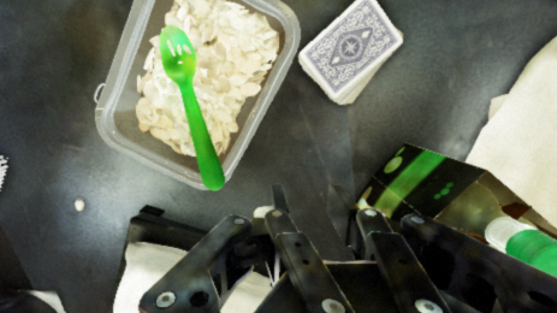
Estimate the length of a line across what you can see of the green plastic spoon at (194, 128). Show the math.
Actual size ≈ 15.7 cm
Opposite edges: (171, 25), (209, 190)
Size in the image = sqrt((209 - 171)^2 + (190 - 25)^2) = 169 px
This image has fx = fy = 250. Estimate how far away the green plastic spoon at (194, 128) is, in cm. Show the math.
Distance from the camera = focal length * actual size / size in the image = 250 * 15.7 / 169 = 23.2 cm
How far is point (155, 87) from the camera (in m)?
0.259
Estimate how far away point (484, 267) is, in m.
0.091
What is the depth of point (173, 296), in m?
0.076
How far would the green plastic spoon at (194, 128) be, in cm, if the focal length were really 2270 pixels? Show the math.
Distance from the camera = focal length * actual size / size in the image = 2270 * 15.7 / 169 = 210.9 cm
